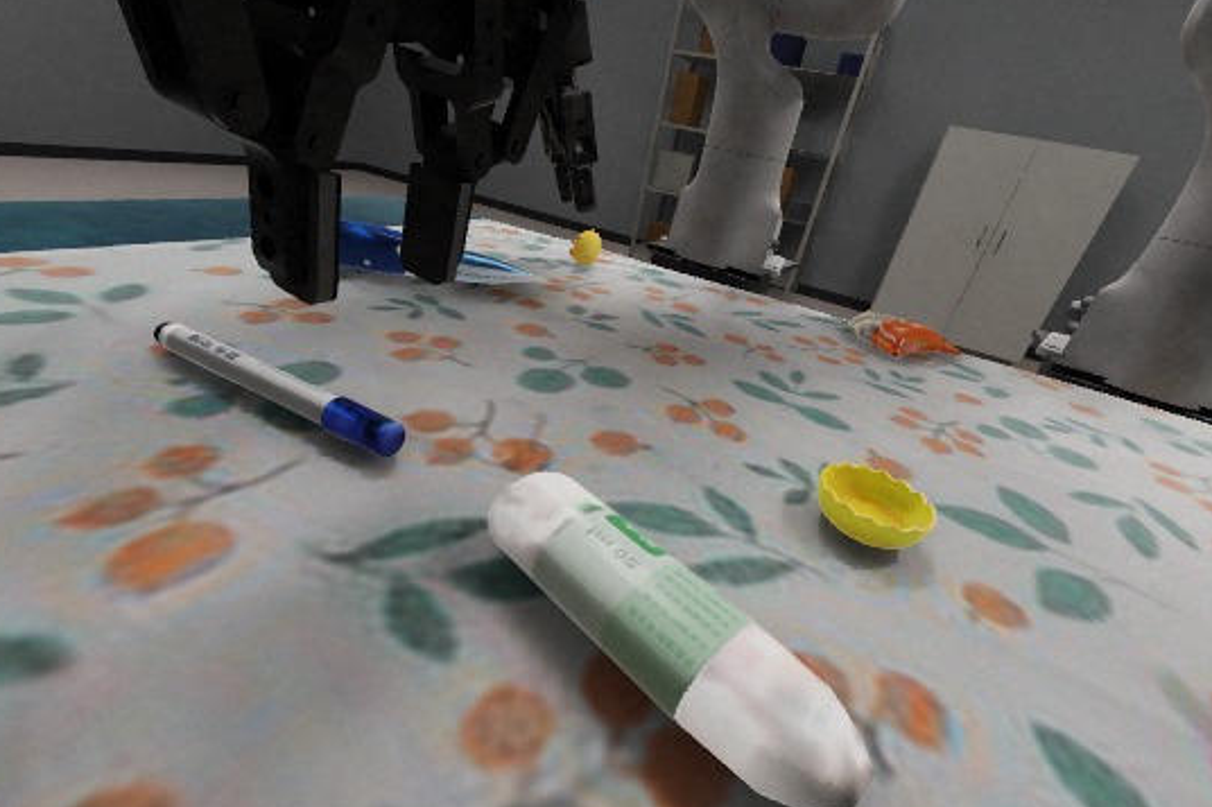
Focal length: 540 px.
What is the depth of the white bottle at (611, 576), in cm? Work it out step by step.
True size ≈ 3.3 cm
Endpoints: (574, 621), (646, 535)
Size in the image = sqrt((646 - 574)^2 + (621 - 535)^2) = 112 px
Depth = focal length * true size / size in the image = 540 * 3.3 / 112 = 15.9 cm
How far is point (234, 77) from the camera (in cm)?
11.2
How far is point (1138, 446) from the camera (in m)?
0.409
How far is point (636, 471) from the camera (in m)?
0.251
